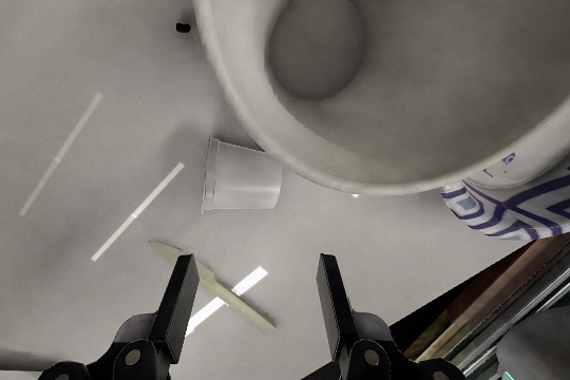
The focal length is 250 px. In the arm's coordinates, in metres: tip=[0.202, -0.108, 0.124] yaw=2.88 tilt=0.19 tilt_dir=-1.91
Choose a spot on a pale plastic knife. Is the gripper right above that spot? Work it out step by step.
Pale plastic knife: pixel (233, 298)
Where the gripper would land: (260, 197)
Error right in the picture ≈ -0.025 m
Error up in the picture ≈ -0.100 m
Picture right, in the arm's axes = (cos(yaw), sin(yaw)) = (cos(2.88), sin(2.88)) = (-0.966, 0.259)
Picture up, in the arm's axes = (-sin(yaw), cos(yaw)) = (-0.259, -0.966)
Move = error right × picture right + error up × picture up = -0.025 × (-0.966, 0.259) + (-0.100) × (-0.259, -0.966) = (0.050, 0.090) m
New position = tip + move = (0.202, -0.108) + (0.050, 0.090) = (0.252, -0.018) m
Distance to move = √(0.050² + 0.090²) = 0.103 m
Lined up (within 0.02 m)? 0.103 ≥ 0.02, so no
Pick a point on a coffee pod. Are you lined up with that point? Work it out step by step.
Coffee pod: pixel (247, 170)
Where the gripper would land: (260, 197)
Error right in the picture ≈ -0.006 m
Error up in the picture ≈ 0.036 m
Picture right, in the arm's axes = (cos(yaw), sin(yaw)) = (cos(2.88), sin(2.88)) = (-0.966, 0.259)
Picture up, in the arm's axes = (-sin(yaw), cos(yaw)) = (-0.259, -0.966)
Move = error right × picture right + error up × picture up = -0.006 × (-0.966, 0.259) + 0.036 × (-0.259, -0.966) = (-0.004, -0.036) m
New position = tip + move = (0.202, -0.108) + (-0.004, -0.036) = (0.198, -0.144) m
Distance to move = √((-0.004)² + (-0.036)²) = 0.036 m
Lined up (within 0.02 m)? 0.036 ≥ 0.02, so no
